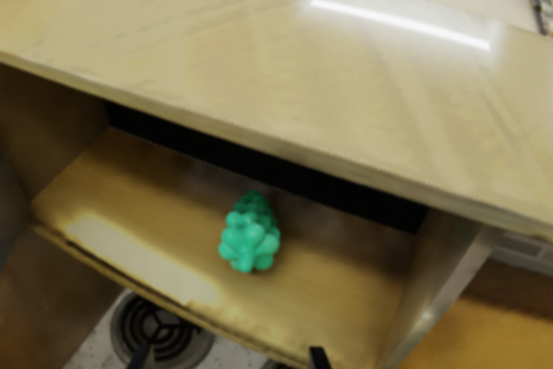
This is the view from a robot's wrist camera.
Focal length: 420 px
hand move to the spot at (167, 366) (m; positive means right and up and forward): (-0.082, -0.167, 0.268)
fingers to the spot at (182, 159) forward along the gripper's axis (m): 0.197
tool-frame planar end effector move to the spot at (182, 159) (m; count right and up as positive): (-0.048, 0.086)
